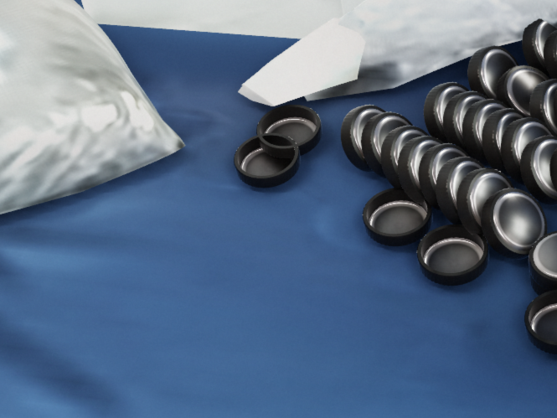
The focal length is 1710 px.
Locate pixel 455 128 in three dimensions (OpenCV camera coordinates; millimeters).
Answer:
(147, -67, 1427)

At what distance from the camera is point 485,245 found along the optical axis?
1358mm

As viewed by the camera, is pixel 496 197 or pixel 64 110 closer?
pixel 496 197

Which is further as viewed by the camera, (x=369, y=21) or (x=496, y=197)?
(x=369, y=21)

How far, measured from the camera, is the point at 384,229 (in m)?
1.410

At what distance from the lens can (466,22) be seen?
4.905 feet

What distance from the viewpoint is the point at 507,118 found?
141.5 centimetres

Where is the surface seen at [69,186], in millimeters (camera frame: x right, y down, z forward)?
(-181, -20, 1482)

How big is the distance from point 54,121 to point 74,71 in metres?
0.058

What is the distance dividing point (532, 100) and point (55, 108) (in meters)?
0.401

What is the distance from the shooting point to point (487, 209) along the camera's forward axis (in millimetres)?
1354

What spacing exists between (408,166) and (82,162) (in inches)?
11.19

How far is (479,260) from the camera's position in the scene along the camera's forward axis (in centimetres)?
136.8

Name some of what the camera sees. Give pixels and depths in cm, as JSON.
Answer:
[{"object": "round black-rimmed cap", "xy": [533, 169], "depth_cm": 137.9}]

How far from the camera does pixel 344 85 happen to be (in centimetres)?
153.6

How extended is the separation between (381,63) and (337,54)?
41 millimetres

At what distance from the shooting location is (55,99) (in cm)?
145.8

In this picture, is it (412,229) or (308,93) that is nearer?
(412,229)
